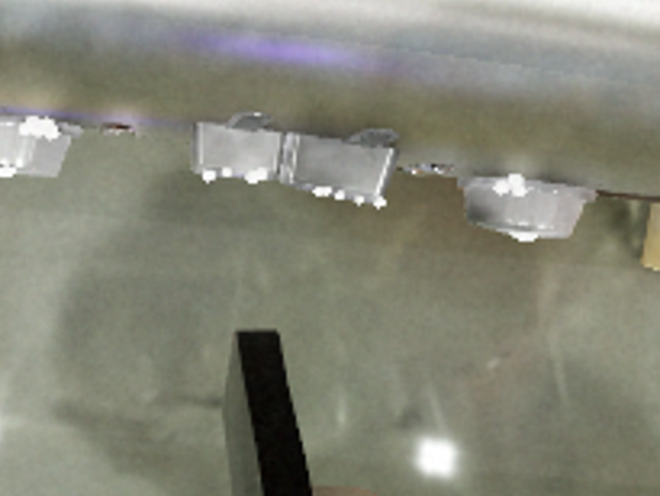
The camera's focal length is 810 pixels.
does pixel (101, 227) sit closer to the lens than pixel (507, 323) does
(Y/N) Y
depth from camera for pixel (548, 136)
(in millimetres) 217 mm
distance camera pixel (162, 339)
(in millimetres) 374 mm
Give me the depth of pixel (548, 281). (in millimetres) 418 mm
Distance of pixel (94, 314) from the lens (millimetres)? 363 mm
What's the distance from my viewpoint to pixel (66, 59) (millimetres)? 175 mm
